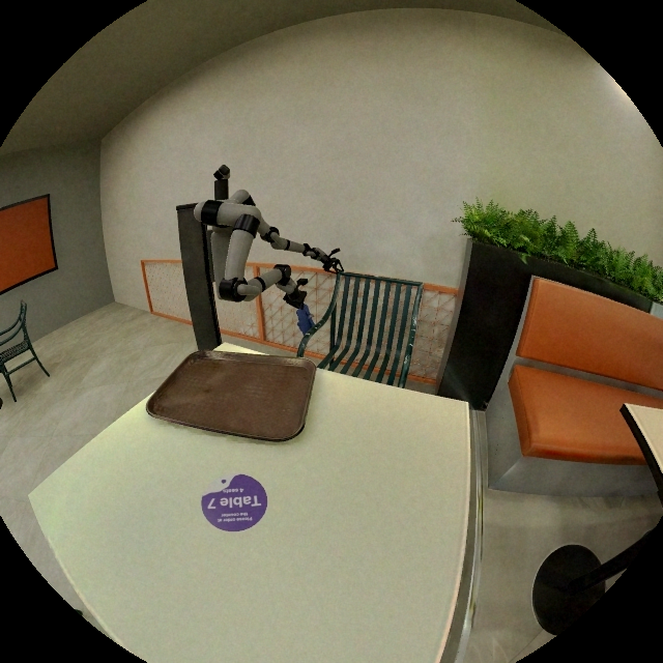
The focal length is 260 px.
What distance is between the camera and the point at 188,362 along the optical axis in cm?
72.5

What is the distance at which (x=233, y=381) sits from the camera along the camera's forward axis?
674 mm

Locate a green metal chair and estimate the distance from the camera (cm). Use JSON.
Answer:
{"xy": [357, 370], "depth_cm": 134.0}

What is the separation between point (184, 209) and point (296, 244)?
0.695 meters

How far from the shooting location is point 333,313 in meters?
1.564

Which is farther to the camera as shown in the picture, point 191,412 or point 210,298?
point 210,298

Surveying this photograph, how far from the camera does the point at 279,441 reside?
0.481m

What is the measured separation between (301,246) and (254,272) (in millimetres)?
756

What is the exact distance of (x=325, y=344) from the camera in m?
2.085

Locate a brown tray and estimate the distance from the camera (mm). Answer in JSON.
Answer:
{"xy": [208, 384], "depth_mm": 653}

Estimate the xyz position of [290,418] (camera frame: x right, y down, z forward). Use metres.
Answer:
(-0.093, 0.196, 0.566)

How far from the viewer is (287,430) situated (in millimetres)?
531

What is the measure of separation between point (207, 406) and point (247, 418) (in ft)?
0.375

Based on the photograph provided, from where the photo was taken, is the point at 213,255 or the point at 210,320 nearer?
the point at 213,255

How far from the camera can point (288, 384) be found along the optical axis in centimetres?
67.5

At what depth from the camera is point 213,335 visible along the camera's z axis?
3.620 ft

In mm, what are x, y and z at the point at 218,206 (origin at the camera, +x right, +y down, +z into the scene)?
(-390, -429, 769)

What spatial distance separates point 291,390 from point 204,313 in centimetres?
63.9

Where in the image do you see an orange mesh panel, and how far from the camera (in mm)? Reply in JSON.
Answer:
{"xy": [290, 349], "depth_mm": 2237}

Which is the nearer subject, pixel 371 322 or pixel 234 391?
pixel 234 391
